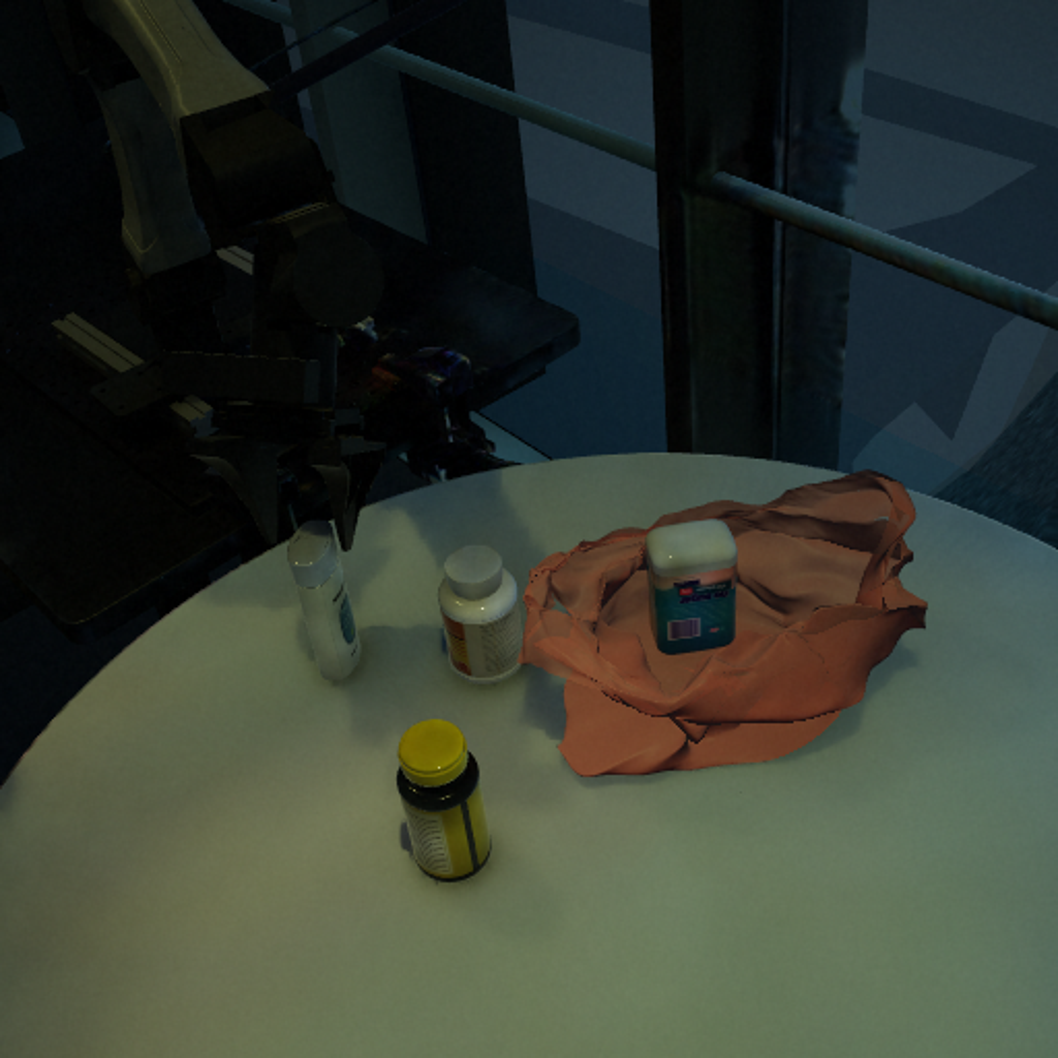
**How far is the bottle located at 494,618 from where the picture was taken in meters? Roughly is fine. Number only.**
0.90

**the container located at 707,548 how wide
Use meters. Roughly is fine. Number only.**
0.06

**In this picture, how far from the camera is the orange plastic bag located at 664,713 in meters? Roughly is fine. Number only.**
0.81

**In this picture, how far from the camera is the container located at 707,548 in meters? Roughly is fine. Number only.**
0.89

